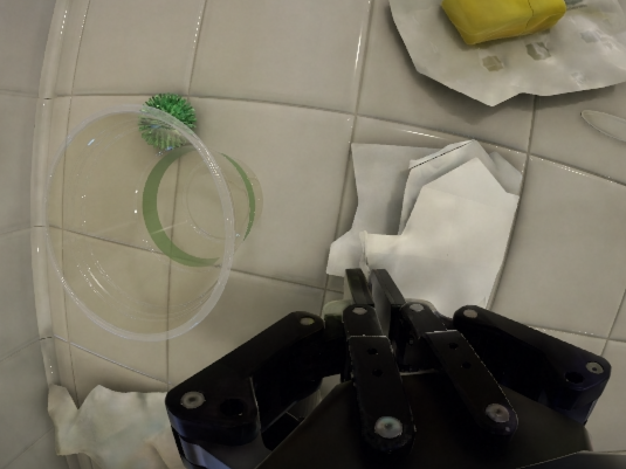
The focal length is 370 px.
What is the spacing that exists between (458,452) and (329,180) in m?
0.177

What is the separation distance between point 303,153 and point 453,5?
12.8cm

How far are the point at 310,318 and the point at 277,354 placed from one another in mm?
22

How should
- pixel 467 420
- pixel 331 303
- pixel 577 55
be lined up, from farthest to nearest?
pixel 577 55, pixel 331 303, pixel 467 420

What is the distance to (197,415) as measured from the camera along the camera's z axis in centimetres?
7.4

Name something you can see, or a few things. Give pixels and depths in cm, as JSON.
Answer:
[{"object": "yellow butter", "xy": [500, 18], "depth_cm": 16.3}]

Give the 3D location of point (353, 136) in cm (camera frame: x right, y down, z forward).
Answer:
(2.5, -5.9, 21.7)

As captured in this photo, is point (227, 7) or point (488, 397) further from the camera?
point (227, 7)

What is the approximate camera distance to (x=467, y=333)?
0.117 metres

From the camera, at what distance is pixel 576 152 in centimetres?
19.5

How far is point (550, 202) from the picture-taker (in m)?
0.204

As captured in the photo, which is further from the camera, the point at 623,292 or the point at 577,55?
the point at 623,292

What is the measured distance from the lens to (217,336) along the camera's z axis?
25.4cm

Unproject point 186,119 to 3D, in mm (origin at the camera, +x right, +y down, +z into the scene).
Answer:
(-75, -69, 206)

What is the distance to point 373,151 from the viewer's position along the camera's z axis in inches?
8.32

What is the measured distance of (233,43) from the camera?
8.47 inches

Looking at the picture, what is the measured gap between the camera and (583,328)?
0.214 metres

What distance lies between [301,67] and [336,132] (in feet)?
0.154
